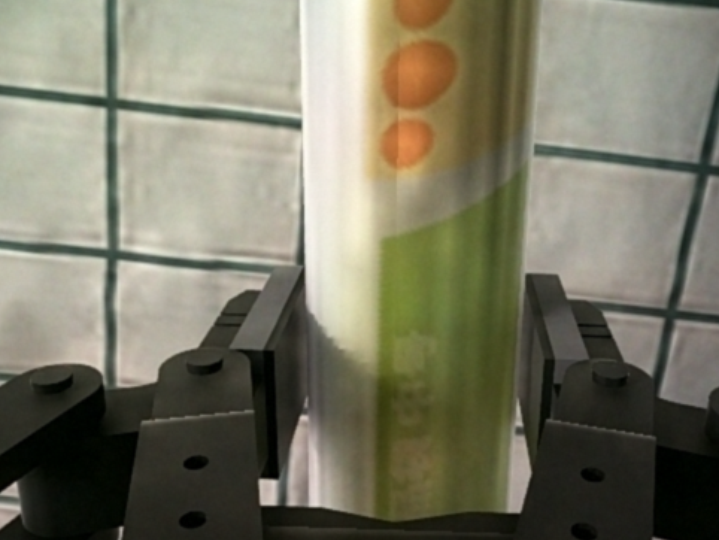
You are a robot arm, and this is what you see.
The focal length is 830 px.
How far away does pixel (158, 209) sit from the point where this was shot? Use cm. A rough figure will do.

approximately 21 cm

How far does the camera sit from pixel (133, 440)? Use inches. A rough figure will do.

approximately 4 in

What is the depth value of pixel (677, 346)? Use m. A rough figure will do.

approximately 0.21 m

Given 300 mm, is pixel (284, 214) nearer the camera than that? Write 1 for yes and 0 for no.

1

